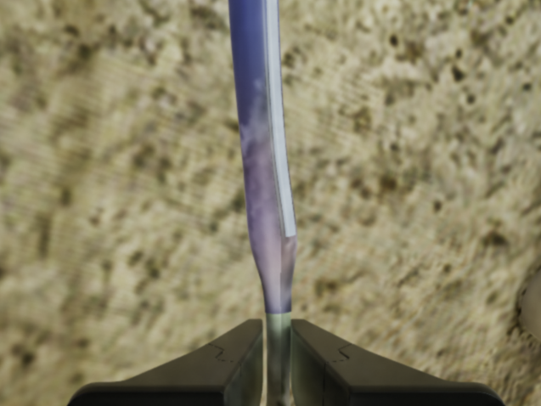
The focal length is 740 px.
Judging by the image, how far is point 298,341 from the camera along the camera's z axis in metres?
0.179

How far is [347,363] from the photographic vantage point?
14.9cm

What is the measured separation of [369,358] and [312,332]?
0.101ft

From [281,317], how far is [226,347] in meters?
0.030

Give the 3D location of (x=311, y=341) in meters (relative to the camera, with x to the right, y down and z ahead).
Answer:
(0.009, 0.032, 0.170)

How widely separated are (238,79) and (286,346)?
0.070 meters

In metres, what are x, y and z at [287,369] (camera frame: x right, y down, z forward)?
(0.004, 0.044, 0.192)

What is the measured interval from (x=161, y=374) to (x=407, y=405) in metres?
0.046

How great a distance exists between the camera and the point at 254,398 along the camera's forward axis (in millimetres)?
175

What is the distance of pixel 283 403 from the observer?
0.626ft

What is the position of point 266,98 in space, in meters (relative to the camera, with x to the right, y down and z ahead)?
(-0.001, -0.026, 0.183)

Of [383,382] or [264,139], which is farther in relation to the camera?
[264,139]

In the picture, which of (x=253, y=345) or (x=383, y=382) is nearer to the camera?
(x=383, y=382)

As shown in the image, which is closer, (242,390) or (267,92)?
(242,390)

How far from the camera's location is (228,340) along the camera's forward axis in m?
0.172

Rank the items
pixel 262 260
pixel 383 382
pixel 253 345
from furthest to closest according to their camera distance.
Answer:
1. pixel 262 260
2. pixel 253 345
3. pixel 383 382

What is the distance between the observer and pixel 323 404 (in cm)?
15.3

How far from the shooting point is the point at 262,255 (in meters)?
0.189

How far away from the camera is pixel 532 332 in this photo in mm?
402

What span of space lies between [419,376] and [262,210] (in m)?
0.065

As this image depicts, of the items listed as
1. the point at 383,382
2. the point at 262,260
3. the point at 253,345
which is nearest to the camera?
the point at 383,382

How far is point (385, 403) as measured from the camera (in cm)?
13.0
